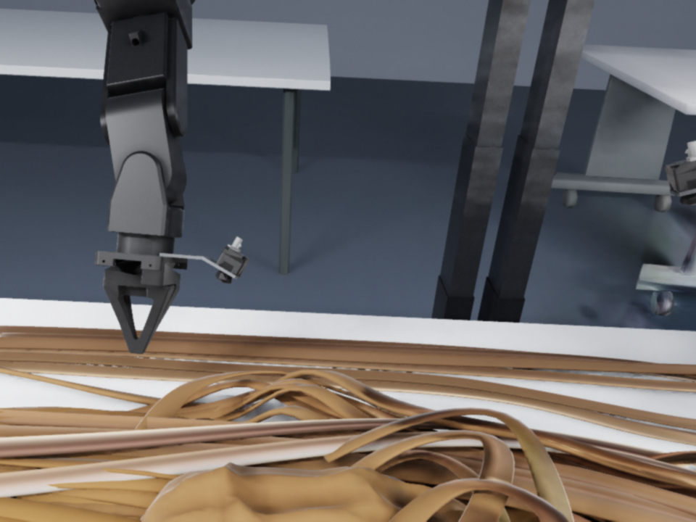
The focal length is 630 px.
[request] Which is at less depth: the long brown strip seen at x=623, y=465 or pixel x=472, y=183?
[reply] The long brown strip seen at x=623, y=465
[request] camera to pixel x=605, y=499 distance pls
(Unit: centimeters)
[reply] Approx. 43.7 centimeters
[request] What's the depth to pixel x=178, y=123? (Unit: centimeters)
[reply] Approx. 61.1 centimeters
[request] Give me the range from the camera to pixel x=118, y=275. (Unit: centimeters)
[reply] Approx. 60.5 centimeters
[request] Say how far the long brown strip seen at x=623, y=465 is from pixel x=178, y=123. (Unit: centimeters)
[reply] Approx. 48.4 centimeters
